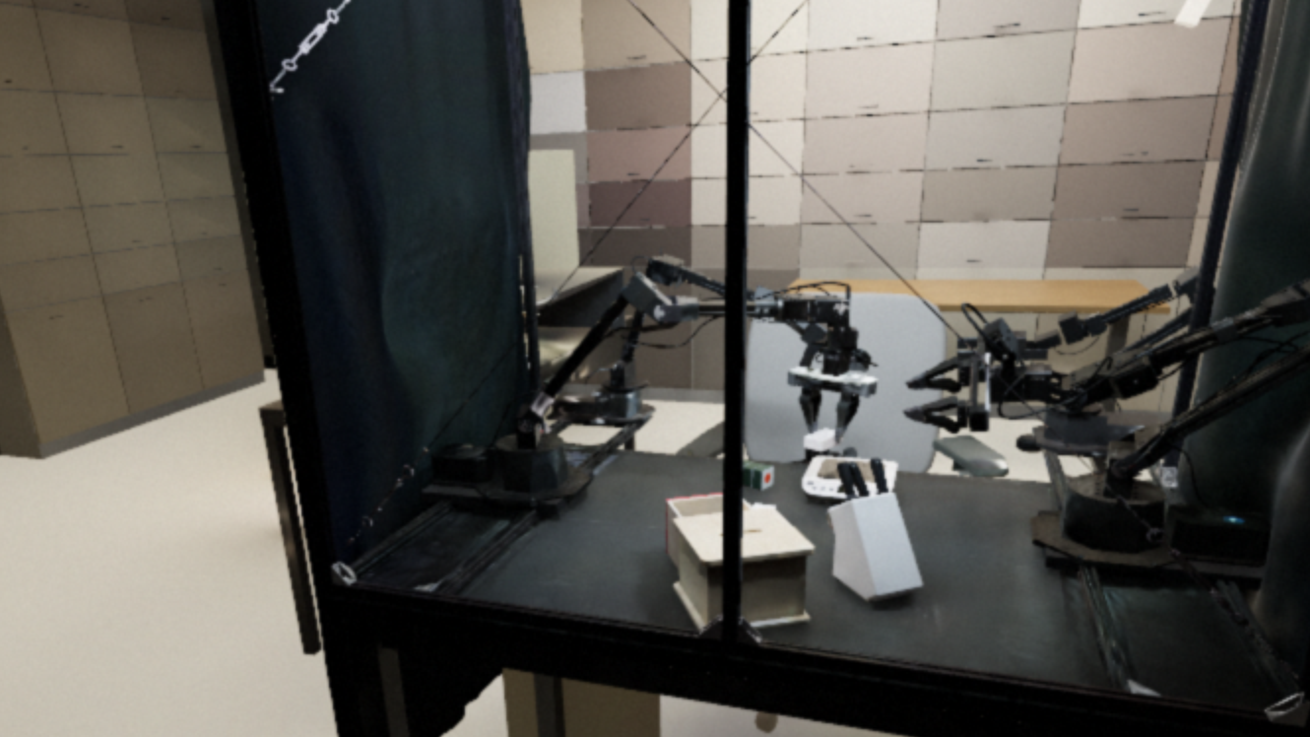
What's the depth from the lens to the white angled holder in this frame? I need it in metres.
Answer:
The camera is 1.20 meters from the white angled holder.
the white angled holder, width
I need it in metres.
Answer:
Just about 0.11 meters.
